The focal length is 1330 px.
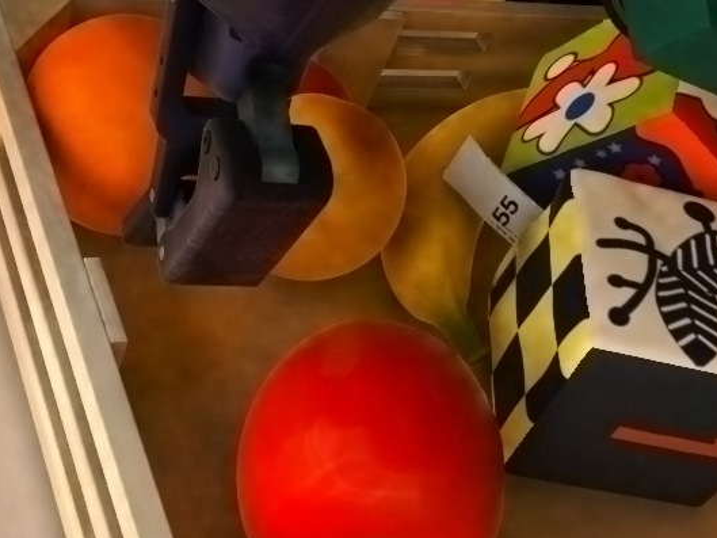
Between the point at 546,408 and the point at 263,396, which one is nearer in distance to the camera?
the point at 263,396

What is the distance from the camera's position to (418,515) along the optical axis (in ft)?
1.09

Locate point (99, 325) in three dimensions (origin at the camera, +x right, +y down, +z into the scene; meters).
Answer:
(-0.070, 0.015, 0.357)

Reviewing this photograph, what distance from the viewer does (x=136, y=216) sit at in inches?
15.05

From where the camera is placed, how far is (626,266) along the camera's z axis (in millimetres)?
403

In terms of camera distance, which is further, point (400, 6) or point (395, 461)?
point (400, 6)

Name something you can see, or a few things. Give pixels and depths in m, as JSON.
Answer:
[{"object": "red apple", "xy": [422, 465], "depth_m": 0.331}]

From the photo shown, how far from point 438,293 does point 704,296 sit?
0.09 meters

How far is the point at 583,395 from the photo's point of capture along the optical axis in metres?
0.40

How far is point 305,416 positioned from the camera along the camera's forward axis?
342 millimetres

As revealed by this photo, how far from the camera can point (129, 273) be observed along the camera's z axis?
0.44 metres

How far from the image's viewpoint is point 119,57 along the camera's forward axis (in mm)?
405

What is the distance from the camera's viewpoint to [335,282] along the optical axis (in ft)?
1.54

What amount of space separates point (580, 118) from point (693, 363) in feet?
0.37

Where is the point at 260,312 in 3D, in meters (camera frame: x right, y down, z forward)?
(-0.033, 0.015, 0.449)

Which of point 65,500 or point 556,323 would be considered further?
point 556,323

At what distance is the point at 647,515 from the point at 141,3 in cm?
24.6
